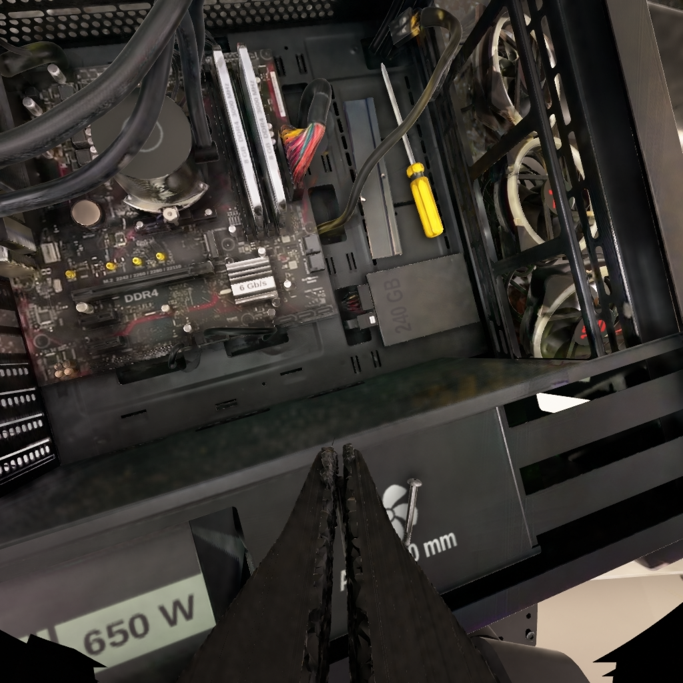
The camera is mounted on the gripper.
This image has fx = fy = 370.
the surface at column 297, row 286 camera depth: 332 mm
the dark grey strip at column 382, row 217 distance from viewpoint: 352 mm
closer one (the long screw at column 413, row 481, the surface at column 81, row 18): The long screw at column 413, row 481
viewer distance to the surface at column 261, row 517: 159 mm
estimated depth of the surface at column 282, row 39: 342 mm
